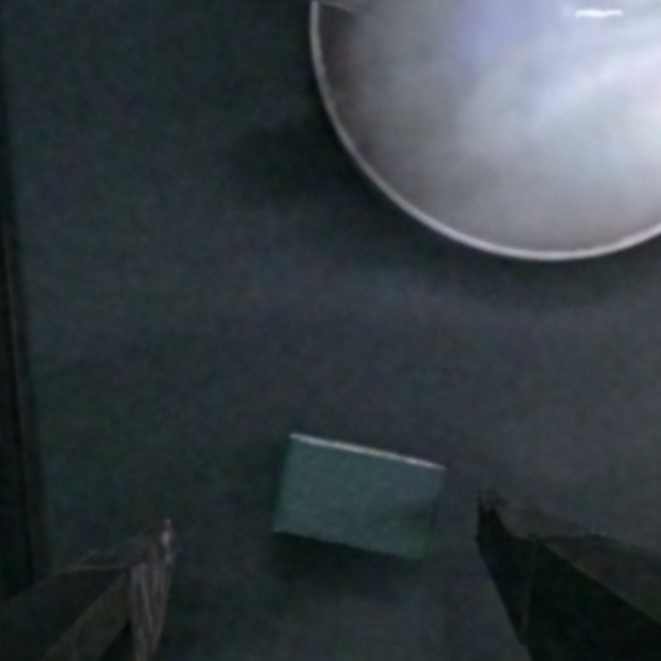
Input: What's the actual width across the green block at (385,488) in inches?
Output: 0.9 in.
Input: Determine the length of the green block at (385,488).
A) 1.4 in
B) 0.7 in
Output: A)
